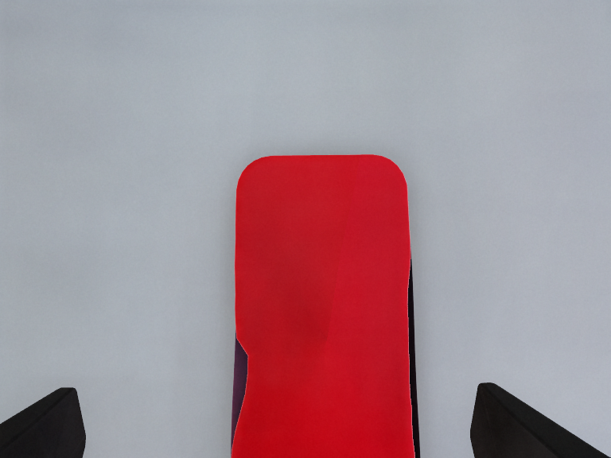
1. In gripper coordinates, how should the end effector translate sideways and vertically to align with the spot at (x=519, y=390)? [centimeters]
7.0 cm right, 3.5 cm down
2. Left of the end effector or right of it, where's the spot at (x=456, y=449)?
Right
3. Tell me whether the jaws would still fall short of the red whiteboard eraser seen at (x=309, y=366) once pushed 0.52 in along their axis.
Yes
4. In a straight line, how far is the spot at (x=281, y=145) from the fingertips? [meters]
0.097 m
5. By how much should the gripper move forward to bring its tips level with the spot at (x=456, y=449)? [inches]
1.4 in
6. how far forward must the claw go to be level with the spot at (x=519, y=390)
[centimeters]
4.5 cm
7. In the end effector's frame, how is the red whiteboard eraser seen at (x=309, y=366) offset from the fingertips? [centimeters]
0.7 cm right, 1.5 cm down, 3.2 cm forward
